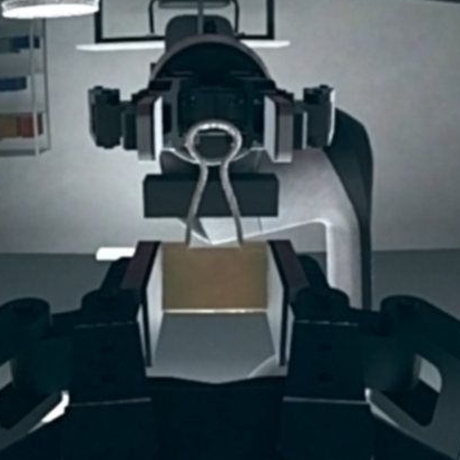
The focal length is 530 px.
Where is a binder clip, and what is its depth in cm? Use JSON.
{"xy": [218, 289], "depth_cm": 15.6}
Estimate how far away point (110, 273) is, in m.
0.142
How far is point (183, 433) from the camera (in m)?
0.074
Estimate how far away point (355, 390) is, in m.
0.073
